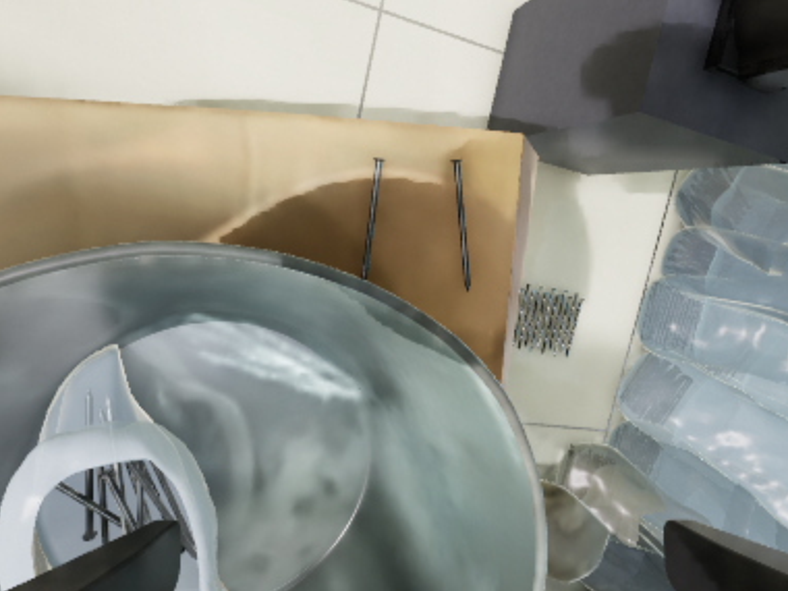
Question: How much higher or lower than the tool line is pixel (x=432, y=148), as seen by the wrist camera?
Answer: Pixel (x=432, y=148) is 11.9 cm up.

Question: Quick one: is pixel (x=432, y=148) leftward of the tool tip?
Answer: no

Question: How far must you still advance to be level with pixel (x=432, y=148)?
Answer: 15.3 cm forward.

